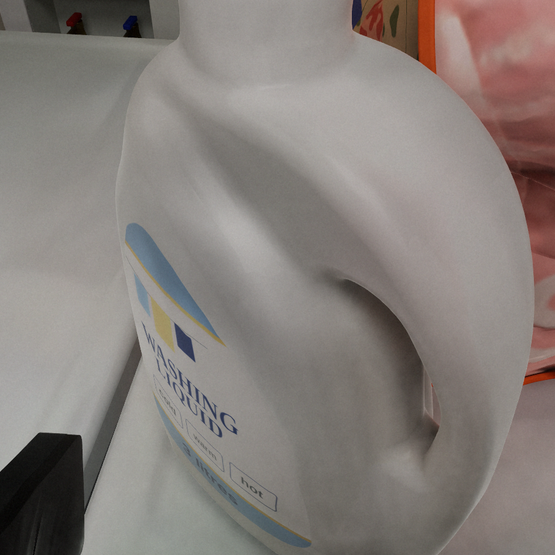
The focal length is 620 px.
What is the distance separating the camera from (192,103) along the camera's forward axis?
19.2 cm

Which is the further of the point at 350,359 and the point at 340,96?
the point at 350,359

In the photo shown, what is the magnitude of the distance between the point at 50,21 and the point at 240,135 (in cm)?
96.0

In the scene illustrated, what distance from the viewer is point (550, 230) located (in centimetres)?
33.4

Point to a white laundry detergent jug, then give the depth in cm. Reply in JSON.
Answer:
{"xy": [273, 159], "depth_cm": 17.6}

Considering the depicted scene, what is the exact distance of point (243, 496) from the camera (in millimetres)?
295

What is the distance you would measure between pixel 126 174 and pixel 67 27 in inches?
36.69

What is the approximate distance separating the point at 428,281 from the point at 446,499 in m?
0.110

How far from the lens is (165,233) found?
0.215 m

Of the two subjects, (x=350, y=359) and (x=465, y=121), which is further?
(x=350, y=359)

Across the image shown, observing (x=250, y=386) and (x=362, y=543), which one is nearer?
(x=250, y=386)

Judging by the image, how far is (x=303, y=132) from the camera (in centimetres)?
17.0

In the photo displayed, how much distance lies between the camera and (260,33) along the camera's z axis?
17.0cm

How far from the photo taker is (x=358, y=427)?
0.245 metres

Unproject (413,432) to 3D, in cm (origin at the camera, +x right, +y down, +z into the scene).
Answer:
(5.6, 6.3, 25.4)

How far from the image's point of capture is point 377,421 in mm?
243

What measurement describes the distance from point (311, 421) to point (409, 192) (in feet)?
0.331

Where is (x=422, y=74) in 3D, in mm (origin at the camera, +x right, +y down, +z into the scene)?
(44, -61, 189)
